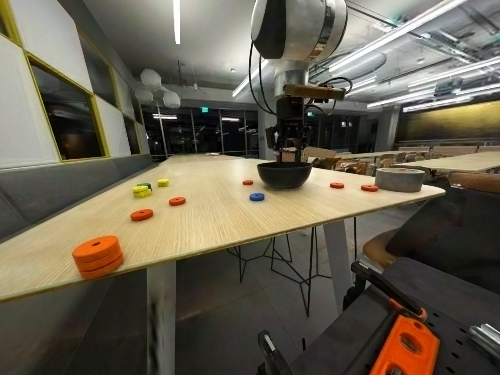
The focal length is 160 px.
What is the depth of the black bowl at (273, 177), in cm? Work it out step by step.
Actual size ≈ 14.4 cm
Opposite edges: (259, 175), (309, 175)
Apparent size = 309 - 259 = 50 px
Distance from the camera = focal length * actual size / apparent size = 160 * 14.4 / 50 = 46.1 cm
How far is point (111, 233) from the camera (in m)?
0.26
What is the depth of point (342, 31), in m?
0.29
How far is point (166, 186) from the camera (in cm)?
56.5
